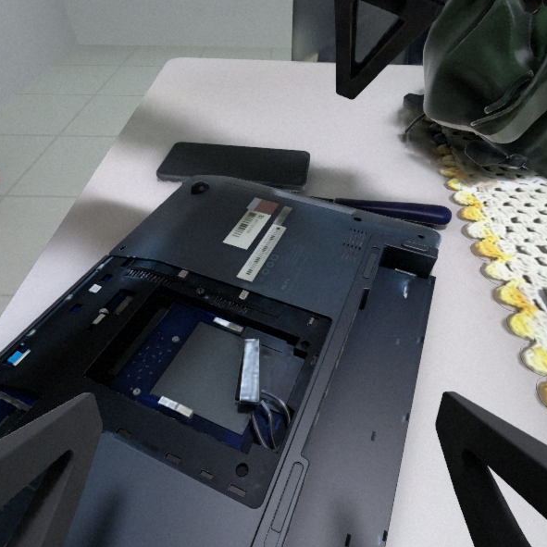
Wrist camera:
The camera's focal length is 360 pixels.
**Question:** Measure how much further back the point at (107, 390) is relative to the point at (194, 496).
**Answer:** 3.7 centimetres.

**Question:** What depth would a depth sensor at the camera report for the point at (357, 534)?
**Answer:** 16.7 centimetres.

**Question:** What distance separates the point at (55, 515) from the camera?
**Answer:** 8.4 centimetres.

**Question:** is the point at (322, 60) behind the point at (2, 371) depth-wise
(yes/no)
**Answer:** Yes.

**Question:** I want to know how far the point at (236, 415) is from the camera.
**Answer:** 19.7 centimetres.

